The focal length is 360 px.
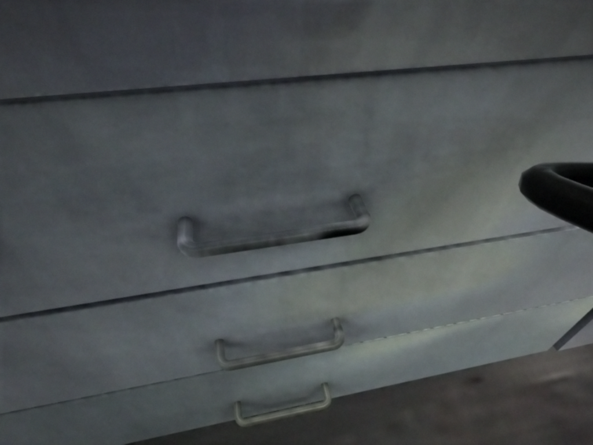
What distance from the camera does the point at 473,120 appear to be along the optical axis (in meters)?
0.198

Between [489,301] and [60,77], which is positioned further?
[489,301]

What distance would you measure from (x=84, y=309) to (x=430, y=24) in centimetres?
25.7

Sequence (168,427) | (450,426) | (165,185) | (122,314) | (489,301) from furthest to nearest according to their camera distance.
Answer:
(450,426) → (168,427) → (489,301) → (122,314) → (165,185)

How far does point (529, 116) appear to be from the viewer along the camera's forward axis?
0.204 metres

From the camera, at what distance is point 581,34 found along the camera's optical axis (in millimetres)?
171

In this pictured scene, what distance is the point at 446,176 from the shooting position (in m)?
0.224

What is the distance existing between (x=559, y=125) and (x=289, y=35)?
17.5 centimetres

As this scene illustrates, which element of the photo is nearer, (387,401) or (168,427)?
(168,427)

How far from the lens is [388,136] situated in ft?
0.634

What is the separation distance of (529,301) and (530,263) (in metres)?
0.079

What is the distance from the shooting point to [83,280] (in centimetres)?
22.0

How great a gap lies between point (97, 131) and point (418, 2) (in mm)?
147

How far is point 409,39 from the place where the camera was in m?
0.155

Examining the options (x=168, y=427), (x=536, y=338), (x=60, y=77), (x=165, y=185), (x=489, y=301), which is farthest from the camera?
(x=536, y=338)

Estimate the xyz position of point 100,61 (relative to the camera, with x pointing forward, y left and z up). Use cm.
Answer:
(13.6, 7.5, 6.2)

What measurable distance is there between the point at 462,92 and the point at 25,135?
8.13 inches

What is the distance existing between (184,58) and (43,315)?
197 millimetres

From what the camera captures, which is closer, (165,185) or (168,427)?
(165,185)

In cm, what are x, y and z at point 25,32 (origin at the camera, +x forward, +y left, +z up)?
(12.5, 9.5, 6.7)

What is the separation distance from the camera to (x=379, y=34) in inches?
5.95

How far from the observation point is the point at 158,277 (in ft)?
0.762

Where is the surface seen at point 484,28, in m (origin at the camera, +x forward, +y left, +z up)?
(0.159, -0.084, 0.086)
